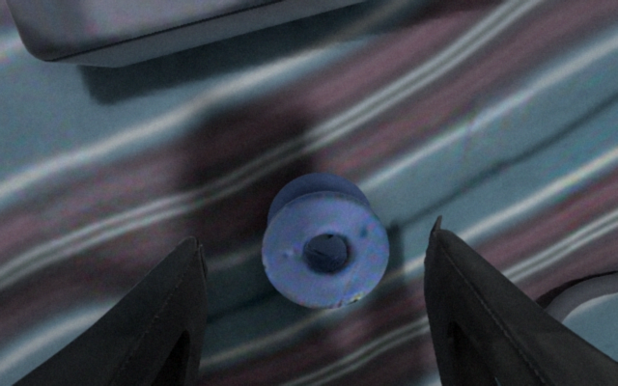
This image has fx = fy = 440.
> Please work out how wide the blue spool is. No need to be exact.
1 inch
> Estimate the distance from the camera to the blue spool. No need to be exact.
4 inches
